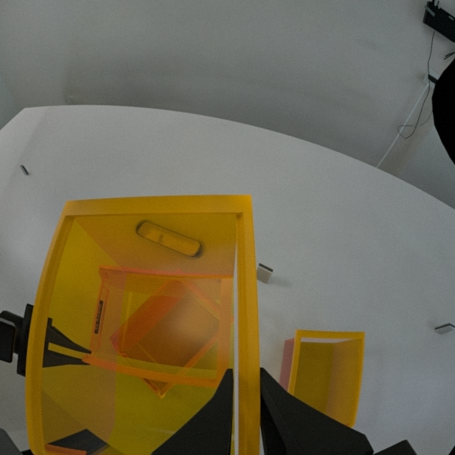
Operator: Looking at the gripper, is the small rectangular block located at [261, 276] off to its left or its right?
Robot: Right!
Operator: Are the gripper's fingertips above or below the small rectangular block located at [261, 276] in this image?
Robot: In the image, the gripper's fingertips are below the small rectangular block located at [261, 276].
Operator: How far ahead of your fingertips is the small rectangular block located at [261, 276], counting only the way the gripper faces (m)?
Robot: The small rectangular block located at [261, 276] is 0.415 metres ahead.
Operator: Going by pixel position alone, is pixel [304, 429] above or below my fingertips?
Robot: Pixel [304, 429] appears below the fingertips in the picture.
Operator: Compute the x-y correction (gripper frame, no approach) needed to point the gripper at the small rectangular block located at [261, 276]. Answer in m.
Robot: The in-plane displacement from the gripper axis to the small rectangular block located at [261, 276] amounts to 0.073 metres right and 0.089 metres down.
